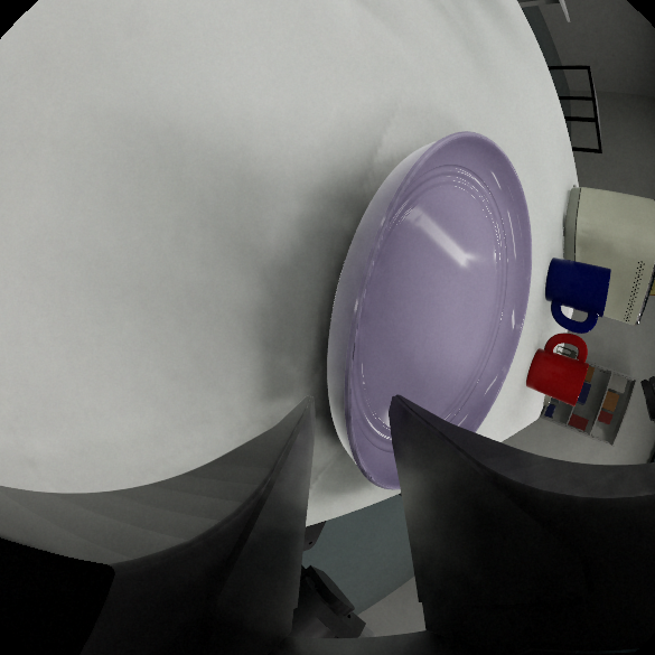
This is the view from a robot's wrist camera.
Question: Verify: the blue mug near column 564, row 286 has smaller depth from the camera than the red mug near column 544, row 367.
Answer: yes

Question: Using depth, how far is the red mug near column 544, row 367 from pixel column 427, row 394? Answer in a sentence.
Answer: The estimated distance from pixel column 427, row 394 to the red mug near column 544, row 367 is 13.4 in.

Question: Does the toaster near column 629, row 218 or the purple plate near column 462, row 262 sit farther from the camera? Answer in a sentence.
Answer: Of the two, the toaster near column 629, row 218 and the purple plate near column 462, row 262, the farther is the toaster.

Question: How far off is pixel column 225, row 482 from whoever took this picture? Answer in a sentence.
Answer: From the lens, pixel column 225, row 482 is about 1.5 in away.

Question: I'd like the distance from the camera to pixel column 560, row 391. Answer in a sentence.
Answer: The camera sees pixel column 560, row 391 at a depth of 14.1 in.

